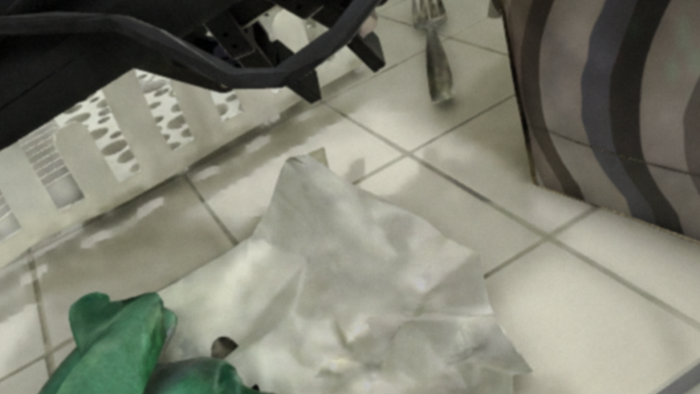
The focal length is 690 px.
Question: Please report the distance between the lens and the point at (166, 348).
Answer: 0.308 m

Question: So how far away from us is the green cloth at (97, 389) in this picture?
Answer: 0.230 m

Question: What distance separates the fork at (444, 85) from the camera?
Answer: 0.450 m

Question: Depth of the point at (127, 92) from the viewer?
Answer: 0.405 m

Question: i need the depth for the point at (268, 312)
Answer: 0.314 m

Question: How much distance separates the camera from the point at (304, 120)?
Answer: 0.473 m

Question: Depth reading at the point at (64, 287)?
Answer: 0.384 m

